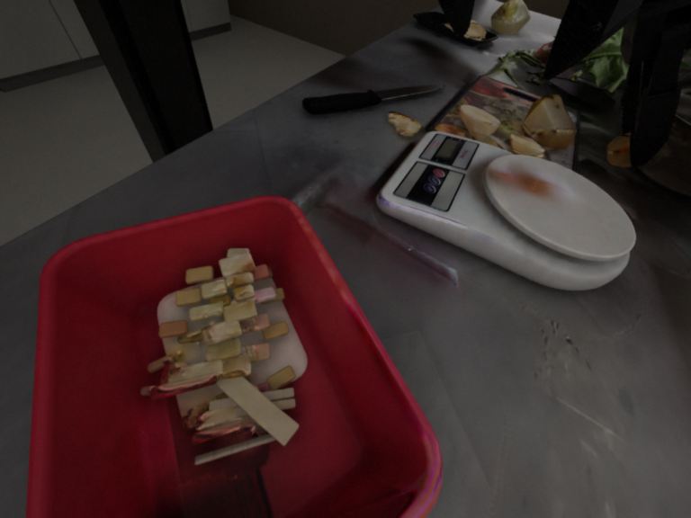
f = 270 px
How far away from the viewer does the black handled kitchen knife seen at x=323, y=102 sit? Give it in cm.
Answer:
Close to 36.8 centimetres.
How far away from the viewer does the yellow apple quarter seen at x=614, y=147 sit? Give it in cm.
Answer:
Close to 35.5 centimetres.
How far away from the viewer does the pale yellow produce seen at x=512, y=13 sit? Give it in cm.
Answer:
Close to 75.6 centimetres.
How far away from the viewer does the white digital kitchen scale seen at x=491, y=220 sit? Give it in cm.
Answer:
Close to 25.6 centimetres.
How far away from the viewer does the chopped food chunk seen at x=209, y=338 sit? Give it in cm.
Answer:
Close to 15.5 centimetres.
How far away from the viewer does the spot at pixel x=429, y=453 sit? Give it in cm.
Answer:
Close to 10.9 centimetres.
